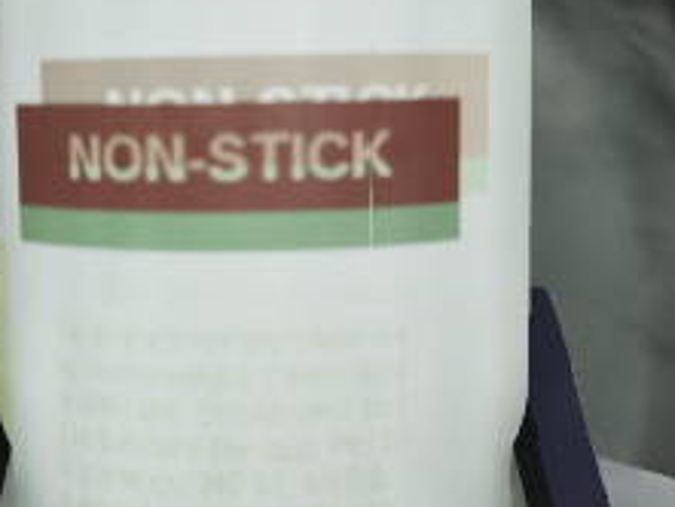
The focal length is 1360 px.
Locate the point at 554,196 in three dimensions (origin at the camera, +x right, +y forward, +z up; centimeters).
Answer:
(3.6, 23.2, 1.0)

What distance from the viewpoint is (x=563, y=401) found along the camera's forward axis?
132 millimetres

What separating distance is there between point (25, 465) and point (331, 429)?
0.029m

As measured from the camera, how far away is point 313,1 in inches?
4.25

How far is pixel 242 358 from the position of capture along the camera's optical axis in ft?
0.363

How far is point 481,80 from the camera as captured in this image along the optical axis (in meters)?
0.117

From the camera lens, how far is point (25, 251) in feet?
0.388

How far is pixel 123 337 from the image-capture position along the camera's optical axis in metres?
0.112

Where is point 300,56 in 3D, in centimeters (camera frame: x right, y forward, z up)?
(-0.3, 10.8, 1.6)

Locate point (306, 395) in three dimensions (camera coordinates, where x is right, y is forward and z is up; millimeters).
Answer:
(-3, 112, -12)

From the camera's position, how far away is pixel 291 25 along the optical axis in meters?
0.108

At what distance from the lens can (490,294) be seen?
0.396 ft

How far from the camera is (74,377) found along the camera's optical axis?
11.5cm
